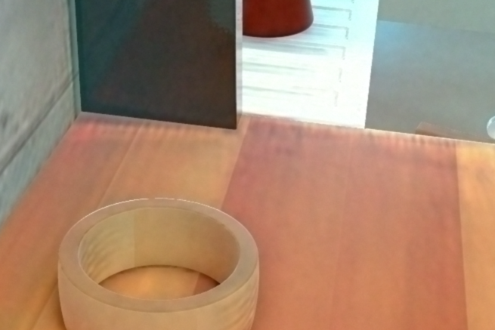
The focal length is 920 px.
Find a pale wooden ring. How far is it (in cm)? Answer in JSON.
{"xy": [134, 236], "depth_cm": 20.3}
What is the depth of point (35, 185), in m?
0.234
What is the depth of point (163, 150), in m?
0.252
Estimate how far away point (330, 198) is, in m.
0.237
